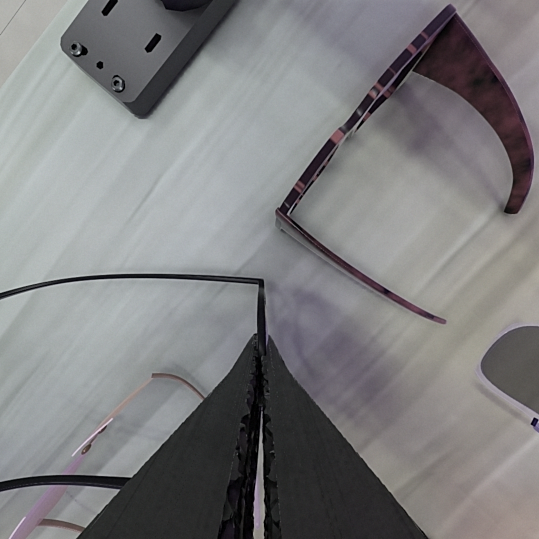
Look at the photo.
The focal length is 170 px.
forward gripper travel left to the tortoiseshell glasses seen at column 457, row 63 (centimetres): 6.1
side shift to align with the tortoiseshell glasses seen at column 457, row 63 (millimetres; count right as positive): +116
